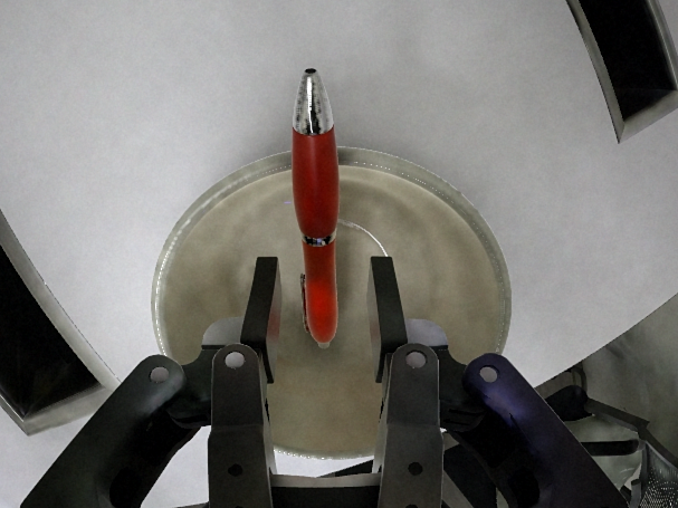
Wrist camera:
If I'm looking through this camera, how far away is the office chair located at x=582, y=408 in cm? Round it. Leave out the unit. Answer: 72
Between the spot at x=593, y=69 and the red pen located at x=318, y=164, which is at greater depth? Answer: spot at x=593, y=69
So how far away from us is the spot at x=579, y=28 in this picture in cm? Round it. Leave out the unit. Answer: 15
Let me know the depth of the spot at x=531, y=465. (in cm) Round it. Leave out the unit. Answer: 7
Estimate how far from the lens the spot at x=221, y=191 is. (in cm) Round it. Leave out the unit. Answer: 11
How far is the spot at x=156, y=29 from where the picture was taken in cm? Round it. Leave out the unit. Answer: 14
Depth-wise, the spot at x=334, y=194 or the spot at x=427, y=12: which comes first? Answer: spot at x=334, y=194
